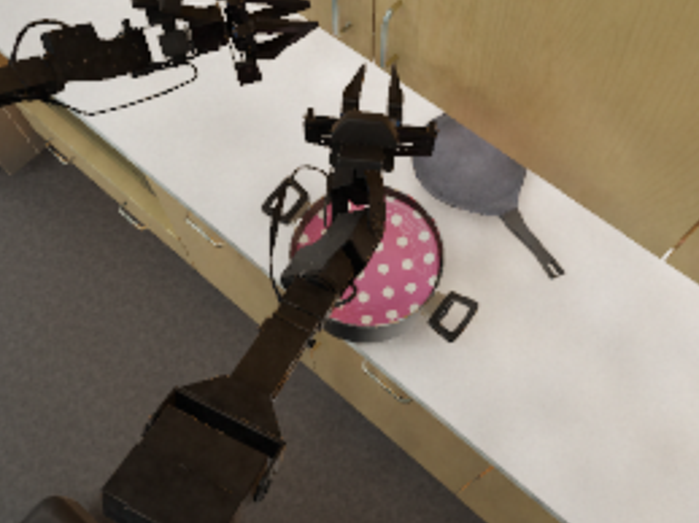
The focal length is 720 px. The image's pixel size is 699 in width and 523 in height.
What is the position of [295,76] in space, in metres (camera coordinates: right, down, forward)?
(-0.106, -0.361, 1.373)

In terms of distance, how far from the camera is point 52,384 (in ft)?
6.652

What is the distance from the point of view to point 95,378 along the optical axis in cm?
203.2

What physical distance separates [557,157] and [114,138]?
0.837 metres

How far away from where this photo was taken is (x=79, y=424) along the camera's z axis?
1985 mm

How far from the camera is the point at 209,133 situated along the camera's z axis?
52.24 inches

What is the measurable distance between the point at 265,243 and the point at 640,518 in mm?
716

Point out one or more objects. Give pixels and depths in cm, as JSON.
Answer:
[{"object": "pot", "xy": [430, 308], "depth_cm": 110.4}]

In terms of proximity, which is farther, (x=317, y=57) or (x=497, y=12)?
(x=317, y=57)

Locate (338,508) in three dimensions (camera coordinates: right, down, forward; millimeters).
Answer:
(-30, 634, 1900)

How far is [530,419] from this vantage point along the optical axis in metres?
1.126

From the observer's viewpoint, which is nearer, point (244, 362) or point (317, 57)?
point (244, 362)

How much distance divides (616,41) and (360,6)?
357 millimetres

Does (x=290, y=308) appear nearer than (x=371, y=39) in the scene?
Yes

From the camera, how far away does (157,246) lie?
2.183 m

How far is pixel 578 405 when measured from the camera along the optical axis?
1.133 m

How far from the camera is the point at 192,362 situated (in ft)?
6.716

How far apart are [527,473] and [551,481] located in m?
0.036
